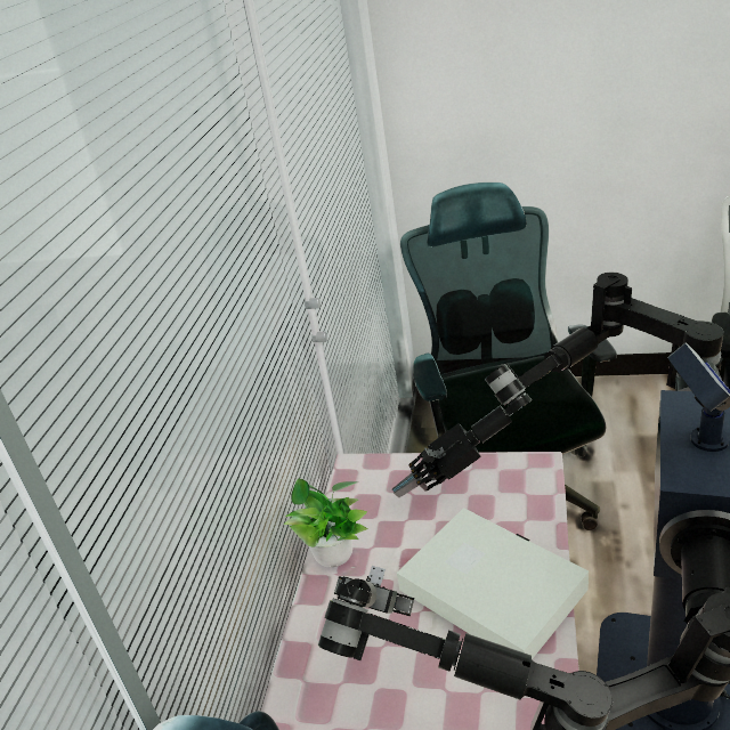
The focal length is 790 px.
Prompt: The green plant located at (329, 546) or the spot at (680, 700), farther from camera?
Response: The green plant located at (329, 546).

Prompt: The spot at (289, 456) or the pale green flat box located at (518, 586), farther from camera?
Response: The spot at (289, 456).

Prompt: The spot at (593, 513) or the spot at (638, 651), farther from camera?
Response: The spot at (593, 513).

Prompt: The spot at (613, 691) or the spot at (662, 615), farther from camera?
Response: The spot at (662, 615).

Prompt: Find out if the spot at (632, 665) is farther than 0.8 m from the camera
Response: Yes.

